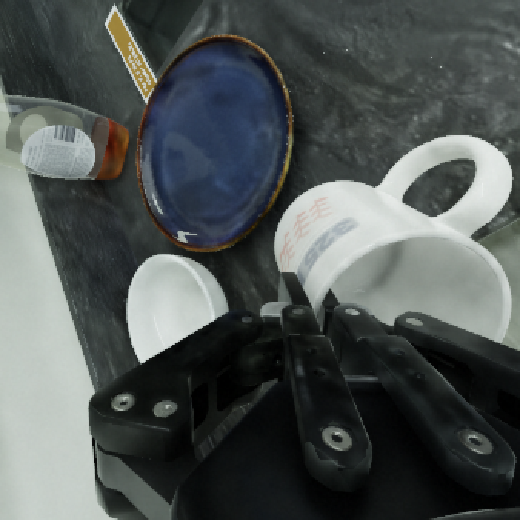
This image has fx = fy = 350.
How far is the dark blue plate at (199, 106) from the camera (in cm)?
35.5
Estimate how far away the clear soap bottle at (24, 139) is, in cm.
40.2
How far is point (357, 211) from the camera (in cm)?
15.6
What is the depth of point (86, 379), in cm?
35.7
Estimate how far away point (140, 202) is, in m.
0.473
